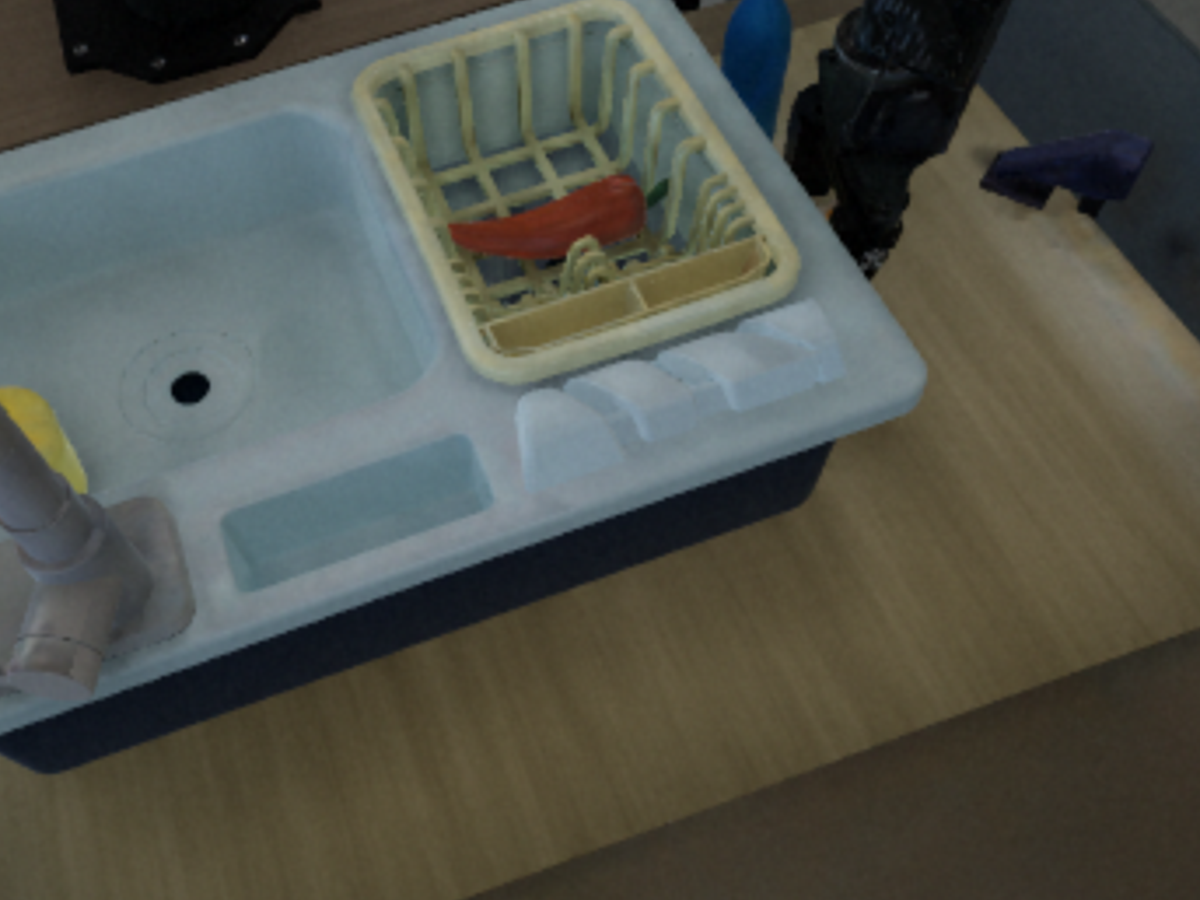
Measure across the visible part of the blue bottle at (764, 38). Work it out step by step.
Actual span ≈ 3.0 cm
Edges: (724, 38), (790, 38)
Span in pixels = 790 - 724 = 66 px
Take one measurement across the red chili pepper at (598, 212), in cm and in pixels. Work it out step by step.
Actual span ≈ 8.7 cm
Edges: (474, 251), (667, 191)
Span in pixels = √((667 - 474)² + (251 - 191)²) = 202 px
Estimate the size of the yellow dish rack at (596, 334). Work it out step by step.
Actual span ≈ 13.3 cm
Edges: (419, 251), (713, 120)
Span in pixels = √((713 - 419)² + (251 - 120)²) = 322 px
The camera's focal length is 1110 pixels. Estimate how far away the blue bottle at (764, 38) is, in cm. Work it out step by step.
Depth = focal length × actual span / span in pixels = 1110 × 3.0 / 66 = 50.5 cm
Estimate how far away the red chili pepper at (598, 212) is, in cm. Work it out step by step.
Depth = focal length × actual span / span in pixels = 1110 × 8.7 / 202 = 47.8 cm
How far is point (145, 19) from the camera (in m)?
0.67
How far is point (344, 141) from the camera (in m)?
0.48
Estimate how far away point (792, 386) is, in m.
0.39
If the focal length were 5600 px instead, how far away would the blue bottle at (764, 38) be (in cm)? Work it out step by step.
Depth = focal length × actual span / span in pixels = 5600 × 3.0 / 66 = 254.5 cm
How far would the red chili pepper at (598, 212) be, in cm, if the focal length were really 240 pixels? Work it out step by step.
Depth = focal length × actual span / span in pixels = 240 × 8.7 / 202 = 10.3 cm
